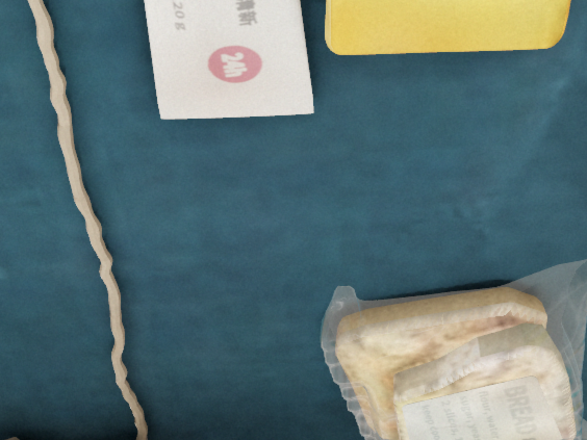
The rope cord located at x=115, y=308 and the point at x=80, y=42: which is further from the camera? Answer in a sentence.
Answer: Checking the rope cord located at x=115, y=308 against the point at x=80, y=42, the farther from the camera turns out to be the rope cord located at x=115, y=308.
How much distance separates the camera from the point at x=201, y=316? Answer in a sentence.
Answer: The scene depth at the point at x=201, y=316 is 422 millimetres.
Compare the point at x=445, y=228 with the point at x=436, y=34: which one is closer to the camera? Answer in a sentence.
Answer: Depth-wise, of the point at x=445, y=228 and the point at x=436, y=34, the nearer is the point at x=436, y=34.
